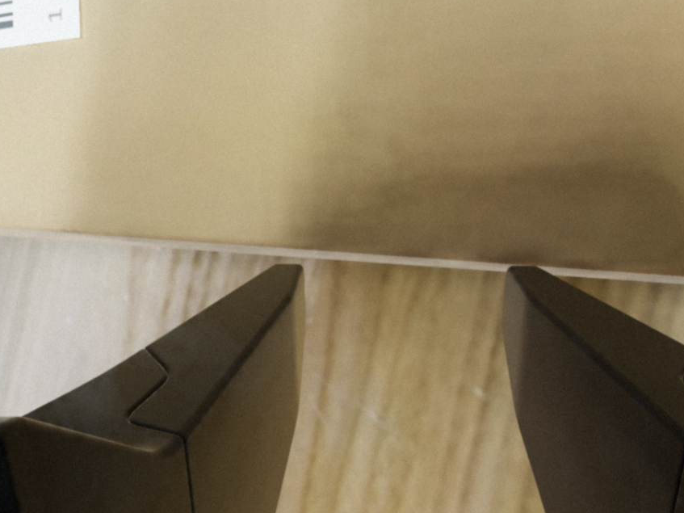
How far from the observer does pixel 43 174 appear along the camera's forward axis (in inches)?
6.35

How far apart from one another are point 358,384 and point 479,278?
0.136 feet

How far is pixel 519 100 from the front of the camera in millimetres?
121

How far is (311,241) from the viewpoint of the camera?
0.445ft

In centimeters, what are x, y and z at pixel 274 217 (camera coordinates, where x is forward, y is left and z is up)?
(13.9, 1.2, 0.7)

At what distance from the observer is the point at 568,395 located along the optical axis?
81mm

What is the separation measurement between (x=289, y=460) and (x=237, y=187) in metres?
0.09

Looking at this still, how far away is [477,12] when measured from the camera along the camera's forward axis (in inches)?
4.88

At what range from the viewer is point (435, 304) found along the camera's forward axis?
187 mm

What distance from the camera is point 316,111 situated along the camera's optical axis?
136 mm

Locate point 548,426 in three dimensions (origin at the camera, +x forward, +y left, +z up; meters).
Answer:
(0.087, -0.024, -0.020)

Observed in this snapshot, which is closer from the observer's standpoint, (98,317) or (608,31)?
(608,31)

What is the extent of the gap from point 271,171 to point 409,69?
0.03m

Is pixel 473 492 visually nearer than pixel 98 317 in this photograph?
Yes

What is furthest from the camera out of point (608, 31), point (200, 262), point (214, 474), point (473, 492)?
point (200, 262)

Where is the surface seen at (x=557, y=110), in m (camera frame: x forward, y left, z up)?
(0.118, -0.034, 0.023)

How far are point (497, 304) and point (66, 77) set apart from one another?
108 millimetres

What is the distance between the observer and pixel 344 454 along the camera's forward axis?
196mm

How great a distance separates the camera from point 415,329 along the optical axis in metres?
0.19

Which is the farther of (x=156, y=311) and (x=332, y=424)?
(x=156, y=311)

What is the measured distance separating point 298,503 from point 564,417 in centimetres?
13.2

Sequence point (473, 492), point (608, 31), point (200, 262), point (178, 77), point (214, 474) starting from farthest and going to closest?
point (200, 262), point (473, 492), point (178, 77), point (608, 31), point (214, 474)

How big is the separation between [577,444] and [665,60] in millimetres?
64
